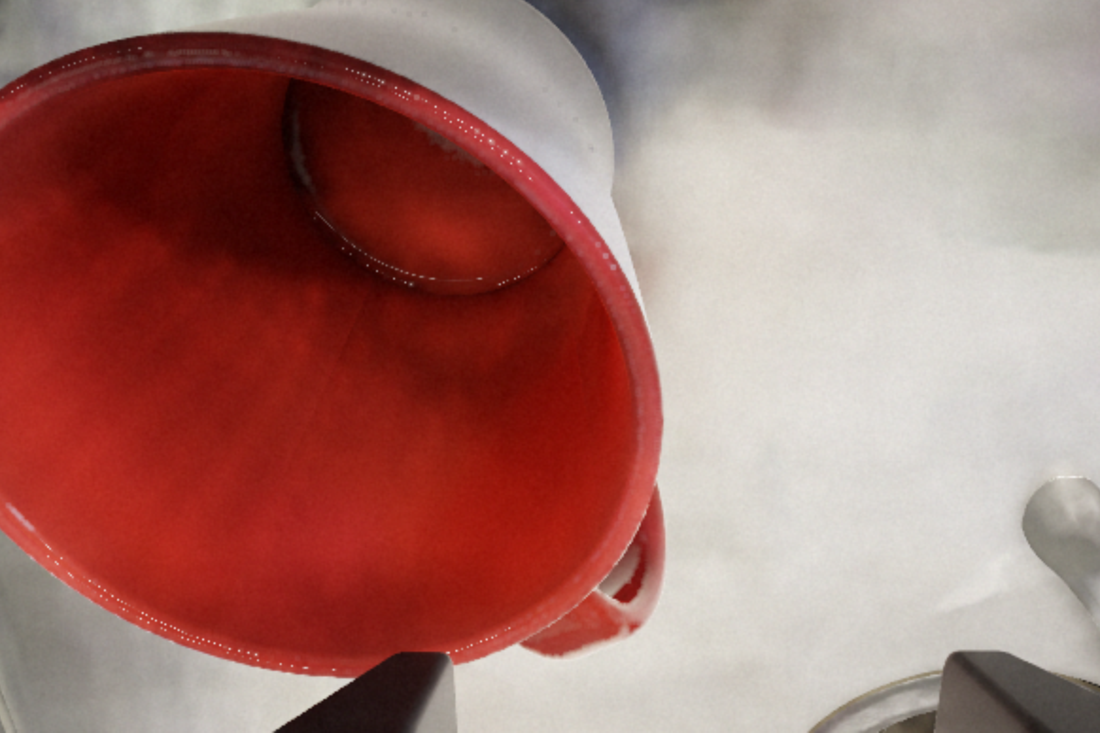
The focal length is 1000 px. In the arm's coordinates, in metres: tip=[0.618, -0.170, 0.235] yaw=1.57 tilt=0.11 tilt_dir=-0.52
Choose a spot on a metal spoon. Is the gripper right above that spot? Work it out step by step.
Metal spoon: pixel (1055, 520)
Going straight down, the gripper lands at: (678, 149)
Gap right in the image ≈ 0.097 m
Gap up in the image ≈ -0.093 m
Image right, in the arm's axes = (cos(yaw), sin(yaw)) = (cos(1.57), sin(1.57)) = (0.001, 1.000)
Image up, in the arm's axes = (-sin(yaw), cos(yaw)) = (-1.000, 0.001)
Move = gap right × image right + gap up × image up = 0.097 × (0.001, 1.000) + (-0.093) × (-1.000, 0.001) = (0.093, 0.097) m
New position = tip + move = (0.618, -0.170) + (0.093, 0.097) = (0.711, -0.073) m
Distance to move = √(0.093² + 0.097²) = 0.134 m
Lined up (within 0.02 m)? 0.134 ≥ 0.02, so no
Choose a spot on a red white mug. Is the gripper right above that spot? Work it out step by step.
Red white mug: pixel (155, 386)
Going straight down, the gripper lands at: (678, 149)
Gap right in the image ≈ -0.081 m
Gap up in the image ≈ -0.019 m
Image right, in the arm's axes = (cos(yaw), sin(yaw)) = (cos(1.57), sin(1.57)) = (0.001, 1.000)
Image up, in the arm's axes = (-sin(yaw), cos(yaw)) = (-1.000, 0.001)
Move = gap right × image right + gap up × image up = -0.081 × (0.001, 1.000) + (-0.019) × (-1.000, 0.001) = (0.019, -0.081) m
New position = tip + move = (0.618, -0.170) + (0.019, -0.081) = (0.637, -0.251) m
Distance to move = √(0.019² + (-0.081)²) = 0.083 m
Lined up (within 0.02 m)? 0.083 ≥ 0.02, so no
